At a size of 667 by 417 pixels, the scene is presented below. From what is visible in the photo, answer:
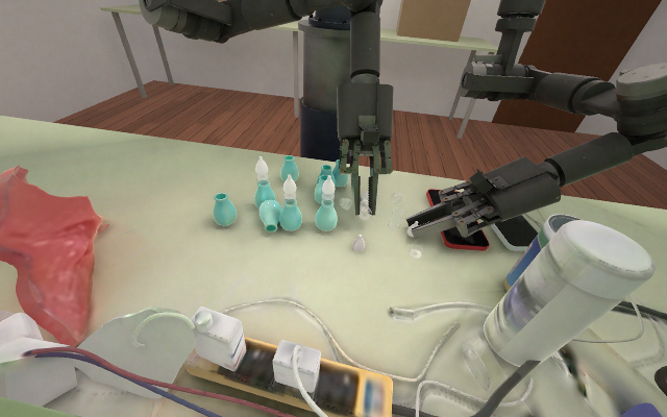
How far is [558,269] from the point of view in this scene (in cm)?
24.4

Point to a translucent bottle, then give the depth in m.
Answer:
(550,302), 0.256 m

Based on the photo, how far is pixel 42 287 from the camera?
0.309 meters

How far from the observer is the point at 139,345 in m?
0.246

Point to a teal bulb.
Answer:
[329, 214]

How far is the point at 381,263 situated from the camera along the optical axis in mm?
424

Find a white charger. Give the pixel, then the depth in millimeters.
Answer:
[216, 332], 241 millimeters

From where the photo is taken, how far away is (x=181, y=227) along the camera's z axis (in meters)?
0.451

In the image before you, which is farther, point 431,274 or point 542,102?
point 542,102

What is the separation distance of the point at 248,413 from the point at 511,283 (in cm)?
36.3

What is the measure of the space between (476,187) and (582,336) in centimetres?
22.8

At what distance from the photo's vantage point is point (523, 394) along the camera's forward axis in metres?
0.298

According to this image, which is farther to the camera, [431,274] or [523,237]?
[523,237]

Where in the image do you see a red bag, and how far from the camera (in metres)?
(44, 225), 0.329 metres

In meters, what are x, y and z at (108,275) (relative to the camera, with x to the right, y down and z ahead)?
(-0.301, 0.090, 0.373)

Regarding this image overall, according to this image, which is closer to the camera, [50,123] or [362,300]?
[362,300]

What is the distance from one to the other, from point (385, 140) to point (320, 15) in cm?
43.8

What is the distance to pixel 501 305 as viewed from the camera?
0.317 metres

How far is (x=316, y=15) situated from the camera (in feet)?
2.257

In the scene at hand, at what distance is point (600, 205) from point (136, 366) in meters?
0.832

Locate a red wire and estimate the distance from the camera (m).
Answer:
(120,370), 0.234 m

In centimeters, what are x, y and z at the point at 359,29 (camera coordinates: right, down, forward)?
(4.0, -27.7, 43.1)
